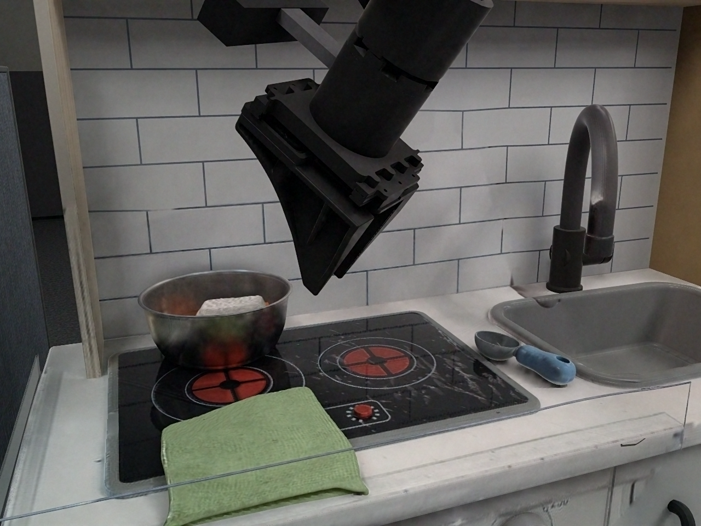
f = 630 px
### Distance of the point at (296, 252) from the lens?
41.4 cm

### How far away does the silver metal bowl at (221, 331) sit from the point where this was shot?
45.6 cm

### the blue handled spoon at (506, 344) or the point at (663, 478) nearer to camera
The point at (663, 478)

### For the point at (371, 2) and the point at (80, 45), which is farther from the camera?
The point at (80, 45)

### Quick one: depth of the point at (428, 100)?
59.2 cm

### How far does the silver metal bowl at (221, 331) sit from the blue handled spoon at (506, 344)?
23.0 cm

